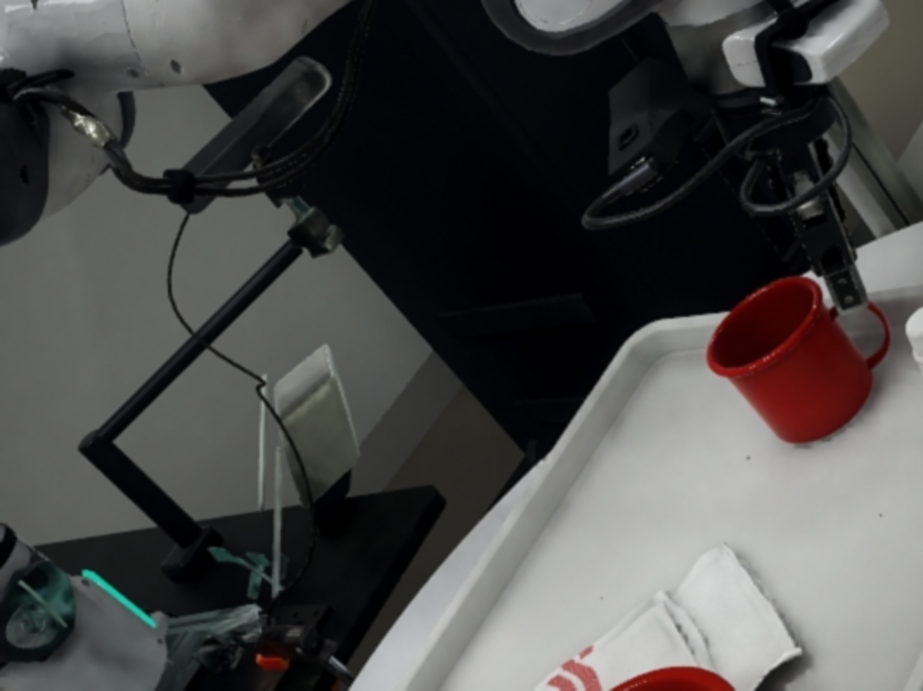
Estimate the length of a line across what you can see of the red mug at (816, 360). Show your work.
Actual span ~ 11.2 cm
Edges: (750, 294), (862, 406)
Span in pixels = sqrt((862 - 750)**2 + (406 - 294)**2) = 158 px
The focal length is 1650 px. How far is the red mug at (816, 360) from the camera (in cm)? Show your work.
Distance from the camera = focal length * actual span / span in pixels = 1650 * 11.2 / 158 = 117.0 cm
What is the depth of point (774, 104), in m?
0.95
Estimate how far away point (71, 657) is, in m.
1.30
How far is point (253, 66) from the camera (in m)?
1.03
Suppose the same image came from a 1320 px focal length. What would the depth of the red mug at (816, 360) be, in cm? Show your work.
Distance from the camera = focal length * actual span / span in pixels = 1320 * 11.2 / 158 = 93.6 cm
